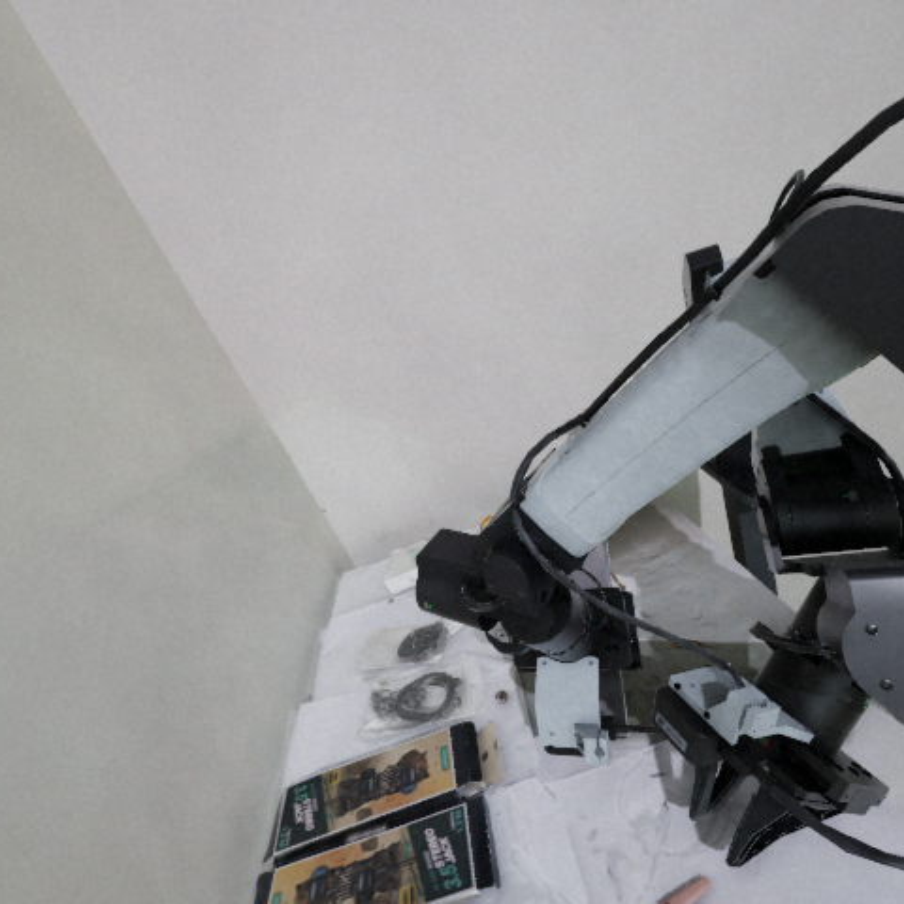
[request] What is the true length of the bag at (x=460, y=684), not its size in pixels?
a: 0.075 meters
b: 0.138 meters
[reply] b
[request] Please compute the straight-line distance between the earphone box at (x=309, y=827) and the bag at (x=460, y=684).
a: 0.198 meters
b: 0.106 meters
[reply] a
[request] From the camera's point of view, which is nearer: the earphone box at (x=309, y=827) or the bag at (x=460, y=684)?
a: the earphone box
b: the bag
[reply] a
